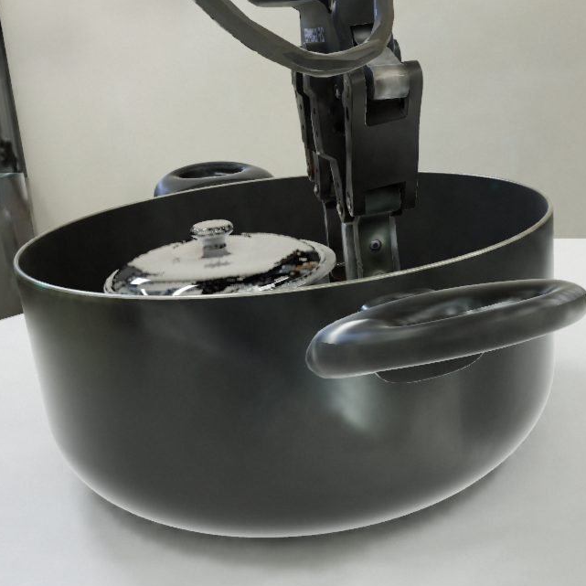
**Question:** Could you estimate how far the point at (260,212) is from the camera? Tell me briefly.
**Answer:** Seen from the camera, the point at (260,212) lies at a depth of 48.8cm.

**Question:** Could you estimate how far the black pot near (405,370) is from the camera? Tell me briefly.
**Answer:** Seen from the camera, the black pot near (405,370) lies at a depth of 23.7cm.

**Question:** Could you estimate how far the point at (441,125) is from the camera? Tell me briefly.
**Answer:** Seen from the camera, the point at (441,125) lies at a depth of 149.9cm.

